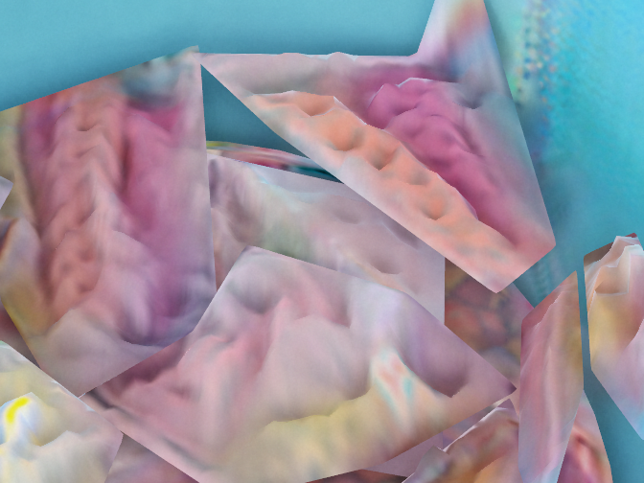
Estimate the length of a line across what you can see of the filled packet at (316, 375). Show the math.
Physical size ≈ 5.8 cm
Endpoints: (200, 482), (407, 294)
Apparent size = √((407 − 200)² + (482 − 294)²) = 280 px
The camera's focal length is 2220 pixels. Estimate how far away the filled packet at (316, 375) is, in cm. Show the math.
Depth = focal length × physical size ÷ apparent size = 2220 × 5.8 ÷ 280 = 46.0 cm
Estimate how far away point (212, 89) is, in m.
0.510
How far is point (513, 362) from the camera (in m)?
0.478
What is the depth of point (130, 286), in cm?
46.1
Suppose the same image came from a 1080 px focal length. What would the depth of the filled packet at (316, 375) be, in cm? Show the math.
Depth = focal length × physical size ÷ apparent size = 1080 × 5.8 ÷ 280 = 22.4 cm
